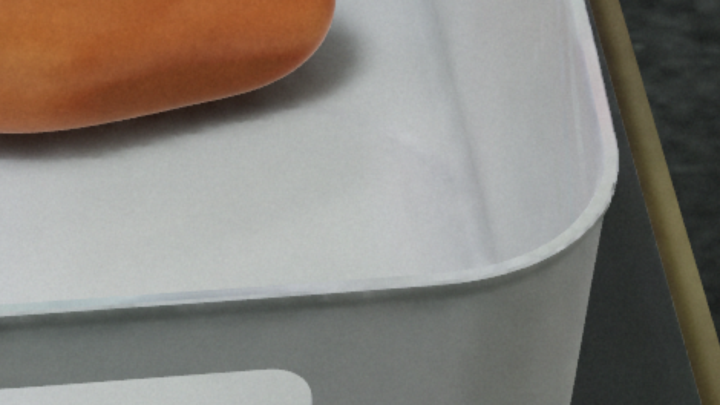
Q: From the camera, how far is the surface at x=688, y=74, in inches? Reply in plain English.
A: About 88.7 inches.
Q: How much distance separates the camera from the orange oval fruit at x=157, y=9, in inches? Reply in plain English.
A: About 32.9 inches from the camera.
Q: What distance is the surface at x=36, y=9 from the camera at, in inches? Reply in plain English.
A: The camera is 32.5 inches from the surface at x=36, y=9.
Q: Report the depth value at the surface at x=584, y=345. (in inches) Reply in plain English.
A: About 31.6 inches from the camera.
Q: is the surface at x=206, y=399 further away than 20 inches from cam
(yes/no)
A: Yes
